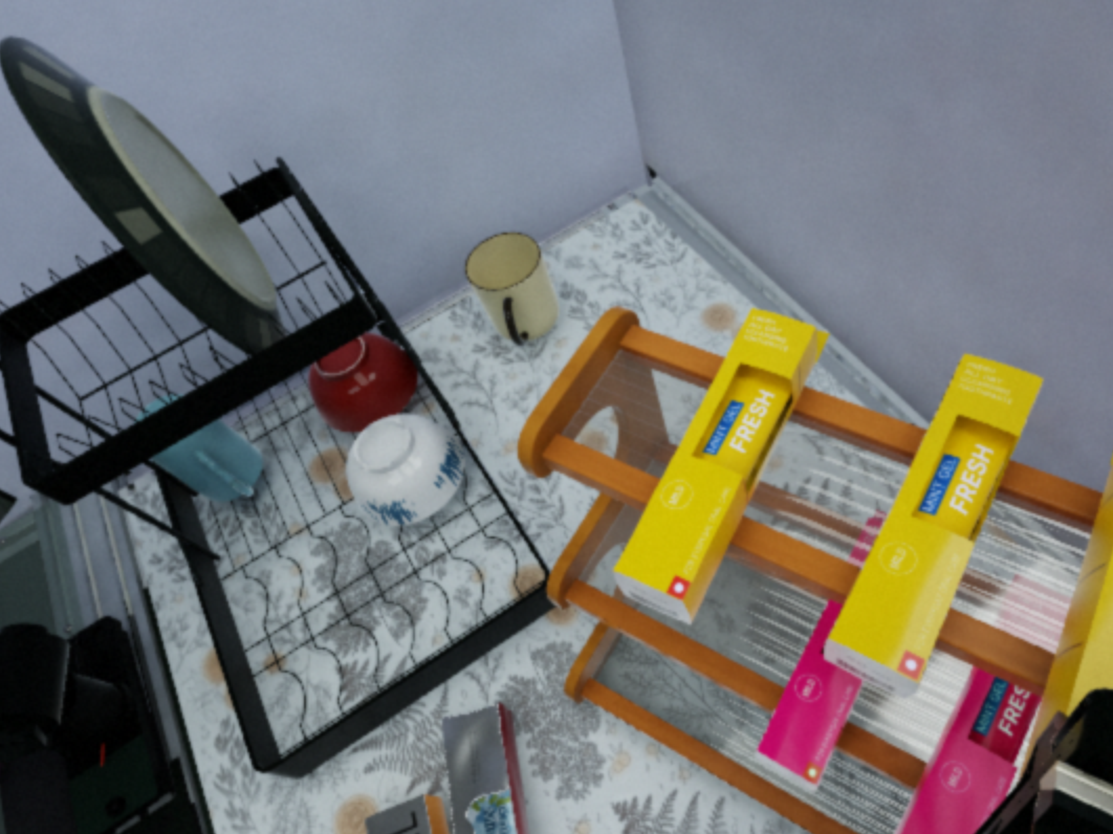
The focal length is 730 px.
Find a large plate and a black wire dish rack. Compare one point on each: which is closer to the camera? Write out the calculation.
Large plate: pixel (239, 294), depth ≈ 51.9 cm
Black wire dish rack: pixel (57, 304), depth ≈ 61.7 cm
Depths: 51.9 < 61.7
Answer: large plate
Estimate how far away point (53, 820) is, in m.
0.634
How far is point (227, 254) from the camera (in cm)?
54.2
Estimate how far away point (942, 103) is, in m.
0.477
